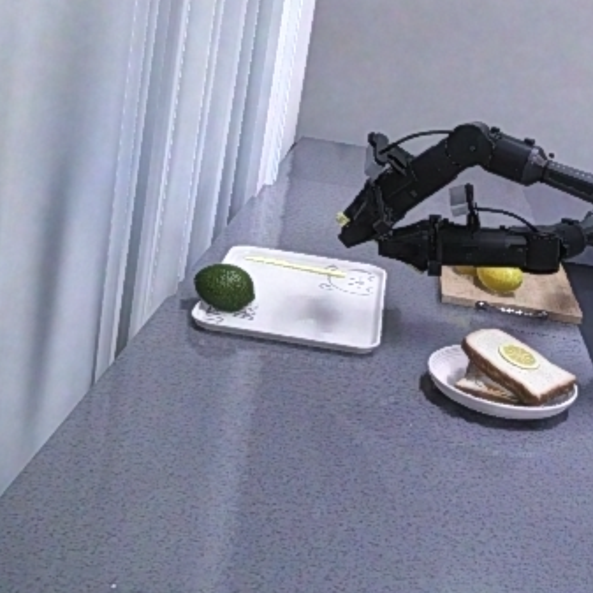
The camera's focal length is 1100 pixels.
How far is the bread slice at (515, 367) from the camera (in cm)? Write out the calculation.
Actual size ≈ 14.0 cm
Edge pixels: (466, 336), (559, 395)
Apparent size = √((559 − 466)² + (395 − 336)²) = 110 px
Distance from the camera = focal length × actual size ÷ apparent size = 1100 × 14.0 ÷ 110 = 140.0 cm
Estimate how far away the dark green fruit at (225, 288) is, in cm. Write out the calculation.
Actual size ≈ 8.2 cm
Edge pixels: (195, 288), (255, 288)
Apparent size = 255 − 195 = 60 px
Distance from the camera = focal length × actual size ÷ apparent size = 1100 × 8.2 ÷ 60 = 150.3 cm
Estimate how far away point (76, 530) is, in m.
0.99
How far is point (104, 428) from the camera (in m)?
1.18
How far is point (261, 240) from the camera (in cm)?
193.6
